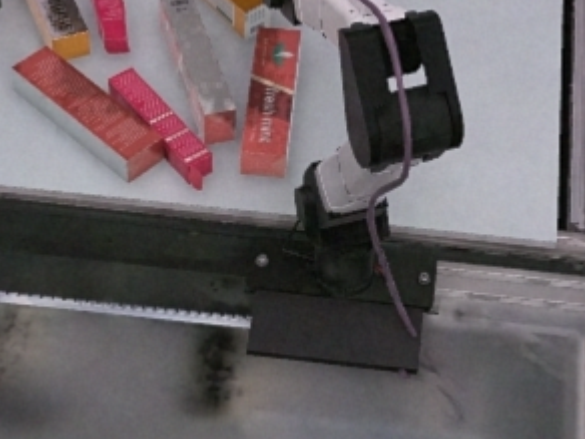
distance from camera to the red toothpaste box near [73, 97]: 2.21 m
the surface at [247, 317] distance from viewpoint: 2.04 m
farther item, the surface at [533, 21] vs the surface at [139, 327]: The surface at [533, 21]
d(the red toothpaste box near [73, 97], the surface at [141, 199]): 0.15 m
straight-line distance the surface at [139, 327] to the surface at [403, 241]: 0.32 m
